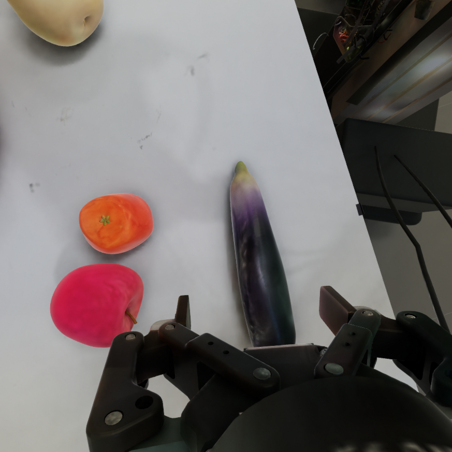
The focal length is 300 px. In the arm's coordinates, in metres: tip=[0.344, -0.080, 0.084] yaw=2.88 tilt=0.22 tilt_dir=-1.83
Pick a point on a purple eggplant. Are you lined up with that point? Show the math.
Purple eggplant: at (264, 298)
Going straight down, the gripper lands at: (235, 275)
Offset right in the picture ≈ 0.022 m
Offset up in the picture ≈ -0.017 m
Picture right, in the arm's axes = (cos(yaw), sin(yaw)) = (cos(2.88), sin(2.88)) = (-0.966, 0.259)
Picture up, in the arm's axes = (-sin(yaw), cos(yaw)) = (-0.259, -0.966)
Move = offset right × picture right + offset up × picture up = 0.022 × (-0.966, 0.259) + (-0.017) × (-0.259, -0.966) = (-0.017, 0.022) m
Goal = tip + move = (0.344, -0.080) + (-0.017, 0.022) = (0.327, -0.058) m
Distance to move = √((-0.017)² + 0.022²) = 0.028 m
Lined up (within 0.02 m)? 0.028 ≥ 0.02, so no
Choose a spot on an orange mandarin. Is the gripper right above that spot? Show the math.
Orange mandarin: at (125, 224)
Going straight down, the gripper lands at: (235, 275)
Offset right in the picture ≈ -0.098 m
Offset up in the picture ≈ 0.059 m
Picture right, in the arm's axes = (cos(yaw), sin(yaw)) = (cos(2.88), sin(2.88)) = (-0.966, 0.259)
Picture up, in the arm's axes = (-sin(yaw), cos(yaw)) = (-0.259, -0.966)
Move = offset right × picture right + offset up × picture up = -0.098 × (-0.966, 0.259) + 0.059 × (-0.259, -0.966) = (0.079, -0.082) m
Goal = tip + move = (0.344, -0.080) + (0.079, -0.082) = (0.423, -0.162) m
Distance to move = √(0.079² + (-0.082)²) = 0.114 m
Lined up (within 0.02 m)? 0.114 ≥ 0.02, so no
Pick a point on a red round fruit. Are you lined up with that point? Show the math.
Red round fruit: at (85, 301)
Going straight down, the gripper lands at: (235, 275)
Offset right in the picture ≈ -0.124 m
Offset up in the picture ≈ 0.001 m
Picture right, in the arm's axes = (cos(yaw), sin(yaw)) = (cos(2.88), sin(2.88)) = (-0.966, 0.259)
Picture up, in the arm's axes = (-sin(yaw), cos(yaw)) = (-0.259, -0.966)
Move = offset right × picture right + offset up × picture up = -0.124 × (-0.966, 0.259) + 0.001 × (-0.259, -0.966) = (0.120, -0.033) m
Goal = tip + move = (0.344, -0.080) + (0.120, -0.033) = (0.464, -0.113) m
Distance to move = √(0.120² + (-0.033)²) = 0.124 m
Lined up (within 0.02 m)? 0.124 ≥ 0.02, so no
